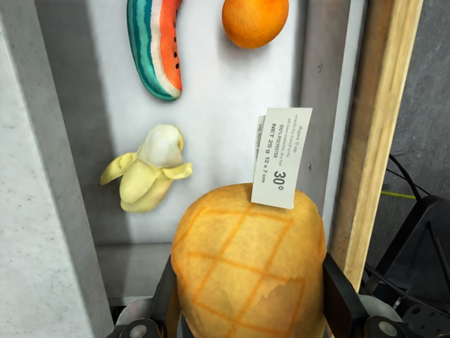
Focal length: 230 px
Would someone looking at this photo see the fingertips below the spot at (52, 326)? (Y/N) N
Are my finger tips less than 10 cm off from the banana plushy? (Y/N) N
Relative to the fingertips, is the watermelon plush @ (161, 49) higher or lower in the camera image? higher
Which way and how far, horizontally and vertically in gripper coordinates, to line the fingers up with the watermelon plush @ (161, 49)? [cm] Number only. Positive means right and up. -7.5, 13.0
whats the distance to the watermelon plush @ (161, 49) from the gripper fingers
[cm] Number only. 20.5
